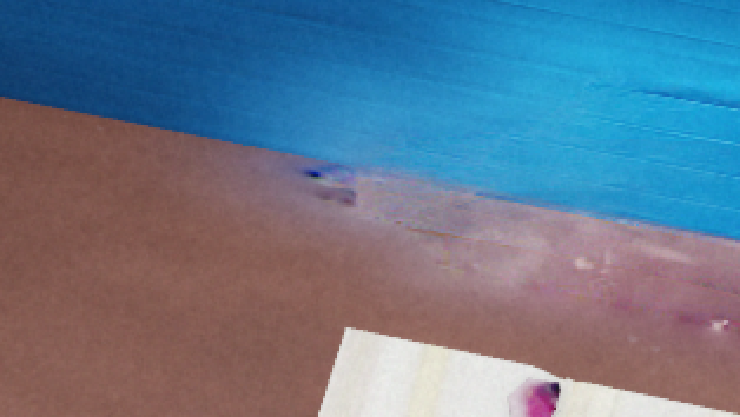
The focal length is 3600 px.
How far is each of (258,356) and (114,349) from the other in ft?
0.641

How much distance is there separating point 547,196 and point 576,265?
106 mm

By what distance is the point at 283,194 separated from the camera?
16.350ft

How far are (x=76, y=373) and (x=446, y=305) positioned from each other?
50.6cm

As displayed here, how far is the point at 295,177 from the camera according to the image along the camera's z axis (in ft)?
16.392

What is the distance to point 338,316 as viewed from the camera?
4.876 metres

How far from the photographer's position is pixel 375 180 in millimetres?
4986

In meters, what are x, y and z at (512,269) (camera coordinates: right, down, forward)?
(0.194, 0.083, 4.896)

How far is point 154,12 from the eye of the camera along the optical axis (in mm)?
4773

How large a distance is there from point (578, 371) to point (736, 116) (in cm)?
43.6

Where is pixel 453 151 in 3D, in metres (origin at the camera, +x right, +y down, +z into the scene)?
(0.113, -0.077, 4.887)

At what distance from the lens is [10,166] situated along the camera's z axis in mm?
5037

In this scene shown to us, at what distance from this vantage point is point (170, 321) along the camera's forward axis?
488.9cm

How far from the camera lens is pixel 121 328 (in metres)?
4.889
